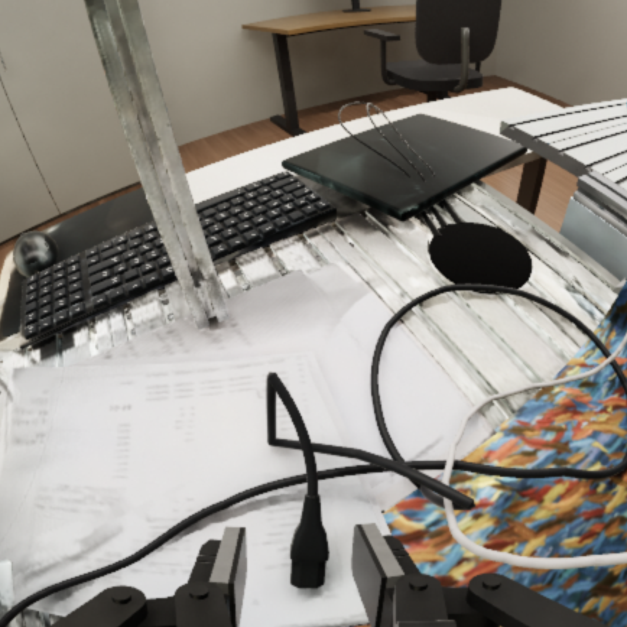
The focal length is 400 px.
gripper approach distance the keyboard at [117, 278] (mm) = 285
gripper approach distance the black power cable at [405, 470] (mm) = 63
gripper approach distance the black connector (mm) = 71
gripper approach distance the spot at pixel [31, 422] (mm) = 175
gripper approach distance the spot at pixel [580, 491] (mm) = 80
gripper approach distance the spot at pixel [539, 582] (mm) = 52
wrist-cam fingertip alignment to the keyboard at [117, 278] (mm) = 177 to the left and 131 up
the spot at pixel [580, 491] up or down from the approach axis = down
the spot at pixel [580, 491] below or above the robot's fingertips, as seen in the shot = above
